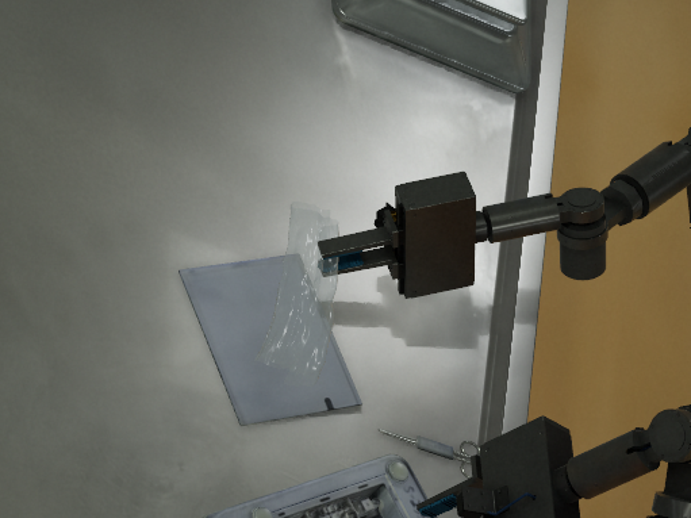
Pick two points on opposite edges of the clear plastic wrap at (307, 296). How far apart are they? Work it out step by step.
Physical size ~ 6.6 cm
Endpoints: (277, 289), (332, 302)
Size in pixels = sqrt((332 - 277)**2 + (302 - 289)**2) = 57 px
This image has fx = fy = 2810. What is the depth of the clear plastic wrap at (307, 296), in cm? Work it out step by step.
Distance = focal length * physical size / size in pixels = 2810 * 6.6 / 57 = 325.4 cm
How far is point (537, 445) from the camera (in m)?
2.77
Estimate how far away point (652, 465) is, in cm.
268.9
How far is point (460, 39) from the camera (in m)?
3.57
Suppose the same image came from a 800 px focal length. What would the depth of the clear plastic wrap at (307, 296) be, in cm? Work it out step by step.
Distance = focal length * physical size / size in pixels = 800 * 6.6 / 57 = 92.6 cm
